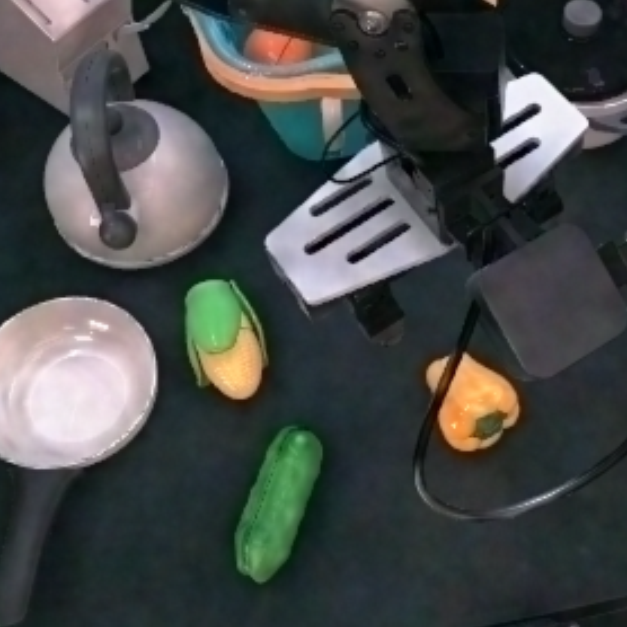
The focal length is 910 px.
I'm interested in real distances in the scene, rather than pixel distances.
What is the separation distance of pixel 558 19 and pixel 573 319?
0.374m

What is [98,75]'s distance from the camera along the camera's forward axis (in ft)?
1.900

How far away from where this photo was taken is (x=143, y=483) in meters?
0.578

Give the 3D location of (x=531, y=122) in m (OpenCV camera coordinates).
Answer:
(0.097, -0.084, 0.393)

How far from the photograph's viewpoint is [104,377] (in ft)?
2.012

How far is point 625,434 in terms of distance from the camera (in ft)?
1.807

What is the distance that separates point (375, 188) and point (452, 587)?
0.837 ft

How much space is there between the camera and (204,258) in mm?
653

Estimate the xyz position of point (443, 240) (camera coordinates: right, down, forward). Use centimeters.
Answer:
(5.3, -3.0, 36.5)

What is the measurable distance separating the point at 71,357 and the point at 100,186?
0.118 meters

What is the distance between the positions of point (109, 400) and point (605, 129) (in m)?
0.379

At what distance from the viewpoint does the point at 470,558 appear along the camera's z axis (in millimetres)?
528

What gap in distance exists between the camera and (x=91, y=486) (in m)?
0.582

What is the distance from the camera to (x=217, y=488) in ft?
1.871
